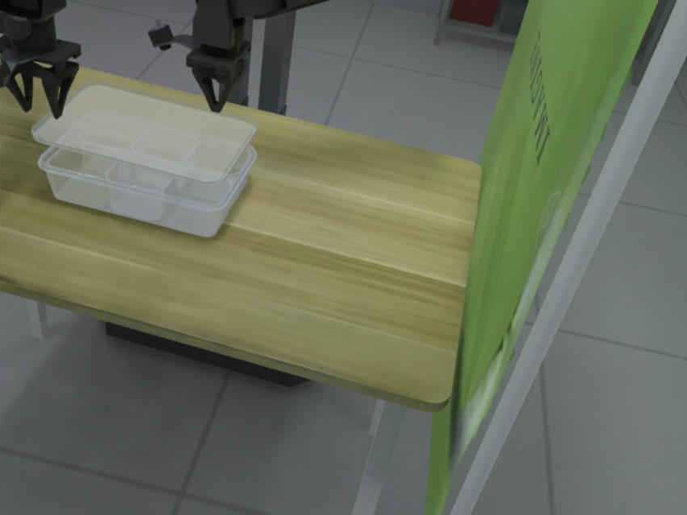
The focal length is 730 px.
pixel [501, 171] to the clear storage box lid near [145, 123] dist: 516mm.
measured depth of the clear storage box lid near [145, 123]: 1055mm.
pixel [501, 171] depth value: 1023mm.
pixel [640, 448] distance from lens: 1842mm.
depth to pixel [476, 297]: 962mm.
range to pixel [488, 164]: 1253mm.
